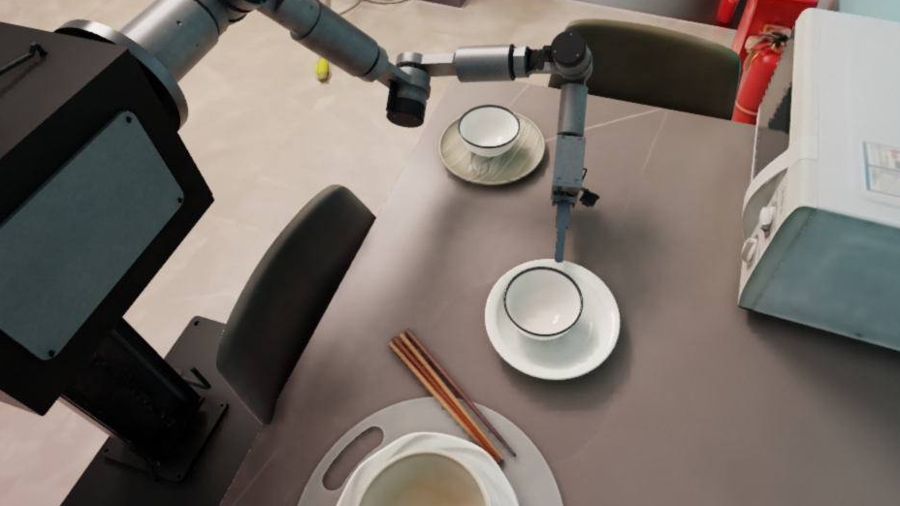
(1) To grasp the white dark-rimmed bowl at pixel [558, 310], what opening width is needed (m)?
Solution: 0.116
(2) Distance of the white dark-rimmed bowl at pixel [558, 310] from the lens (m)?
Solution: 0.911
